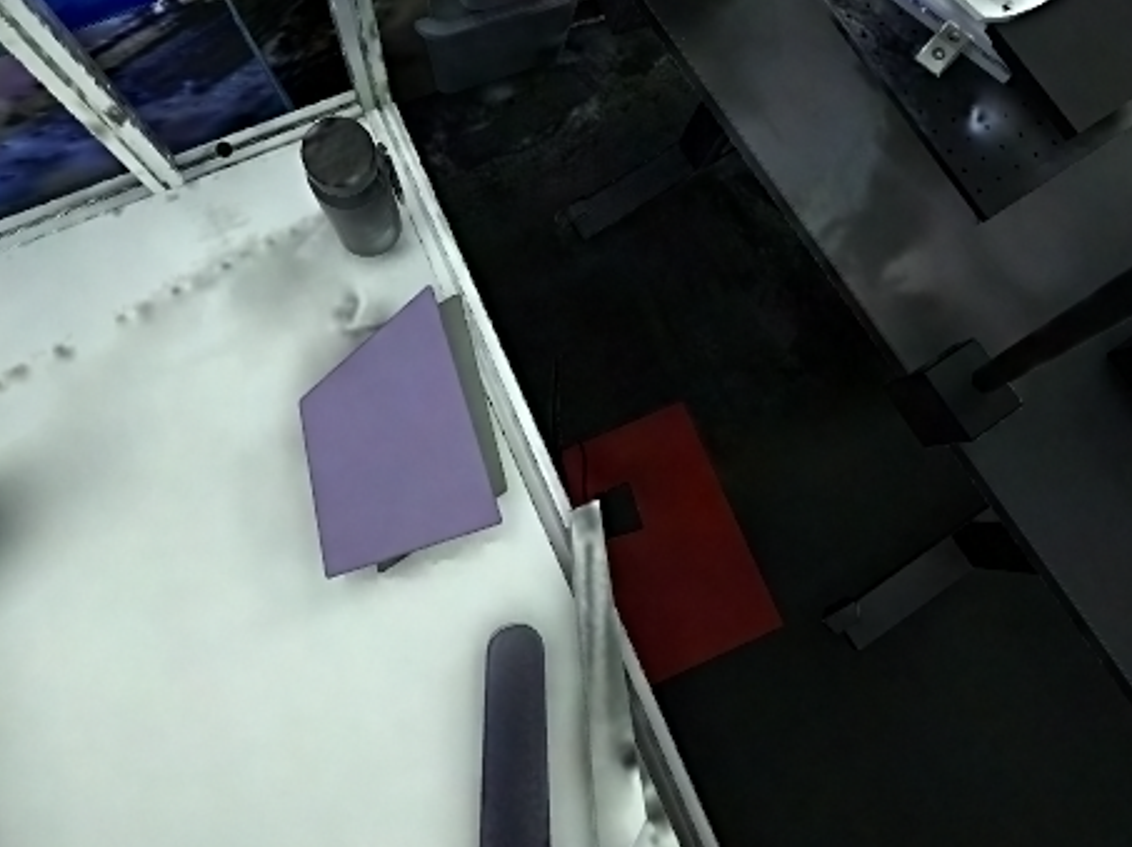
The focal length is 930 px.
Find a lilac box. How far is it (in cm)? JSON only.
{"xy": [421, 460], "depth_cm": 94.7}
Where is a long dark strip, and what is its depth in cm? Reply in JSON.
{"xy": [518, 803], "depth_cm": 91.9}
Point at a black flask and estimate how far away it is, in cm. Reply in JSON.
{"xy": [368, 201], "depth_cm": 89.9}
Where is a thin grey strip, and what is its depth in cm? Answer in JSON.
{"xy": [615, 843], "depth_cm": 92.2}
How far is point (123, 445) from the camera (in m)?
1.02
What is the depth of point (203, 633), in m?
0.98
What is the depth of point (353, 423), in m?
0.95
